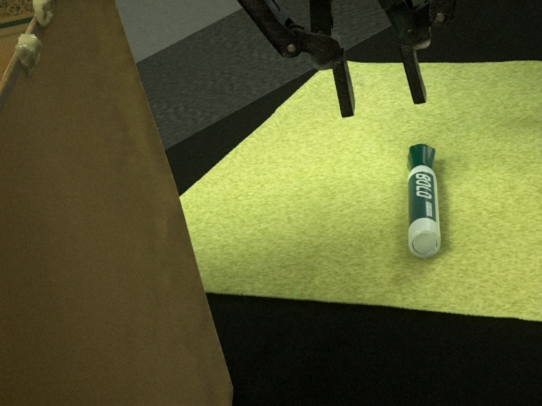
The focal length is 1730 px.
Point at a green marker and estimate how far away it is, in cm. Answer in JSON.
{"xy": [417, 191], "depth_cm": 101.1}
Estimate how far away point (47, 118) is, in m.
0.64
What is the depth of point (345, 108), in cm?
98.3
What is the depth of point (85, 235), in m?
0.66
